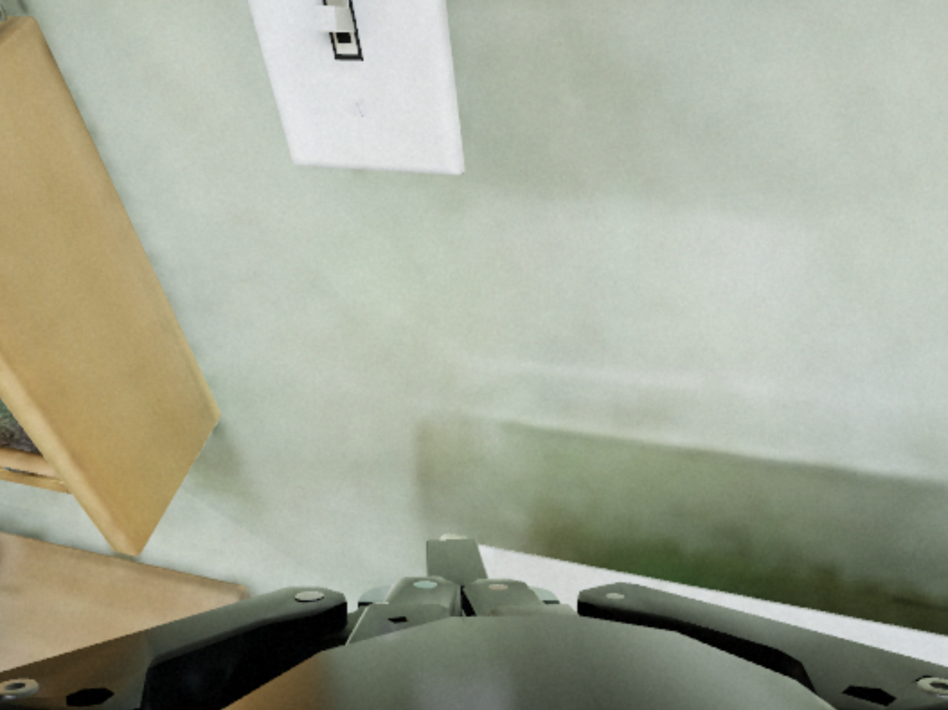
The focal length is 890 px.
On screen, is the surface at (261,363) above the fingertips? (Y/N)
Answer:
Y.
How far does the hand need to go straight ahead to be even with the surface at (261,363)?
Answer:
10.8 inches.
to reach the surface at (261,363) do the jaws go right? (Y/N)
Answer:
N.
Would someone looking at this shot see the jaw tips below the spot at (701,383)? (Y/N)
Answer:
Y.
